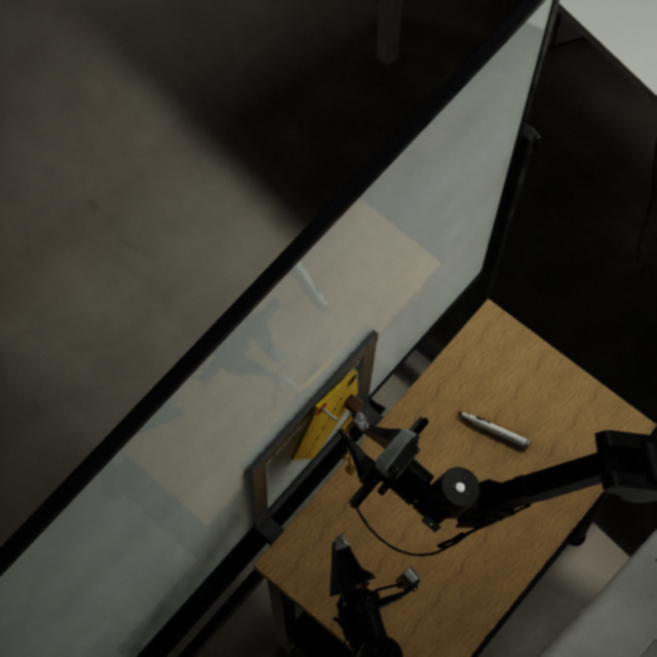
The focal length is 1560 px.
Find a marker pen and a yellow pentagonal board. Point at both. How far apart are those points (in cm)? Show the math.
Marker pen: at (501, 432), depth ≈ 260.7 cm
Yellow pentagonal board: at (344, 388), depth ≈ 238.2 cm
Offset across the image ≈ 27.7 cm
Depth offset = 260.7 - 238.2 = 22.5 cm
Distance = sqrt(offset across the image^2 + depth offset^2) = sqrt(27.7^2 + 22.5^2) = 35.7 cm
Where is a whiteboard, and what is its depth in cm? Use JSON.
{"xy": [396, 254], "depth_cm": 220.2}
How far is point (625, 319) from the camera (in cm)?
347.7
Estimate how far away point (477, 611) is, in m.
2.507
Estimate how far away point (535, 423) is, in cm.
262.8
